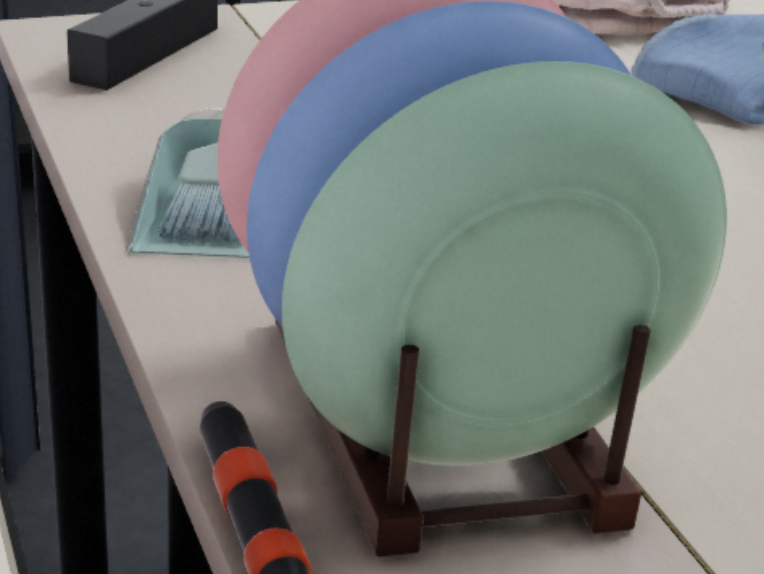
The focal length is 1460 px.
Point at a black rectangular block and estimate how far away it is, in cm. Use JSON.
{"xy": [112, 57], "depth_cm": 110.2}
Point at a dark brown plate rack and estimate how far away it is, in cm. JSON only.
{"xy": [402, 528], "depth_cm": 64.1}
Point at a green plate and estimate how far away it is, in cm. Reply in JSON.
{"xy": [553, 203], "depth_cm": 57.9}
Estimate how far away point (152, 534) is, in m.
1.927
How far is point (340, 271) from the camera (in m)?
0.590
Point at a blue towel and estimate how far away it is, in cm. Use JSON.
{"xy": [703, 63], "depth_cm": 108.6}
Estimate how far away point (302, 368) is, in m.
0.631
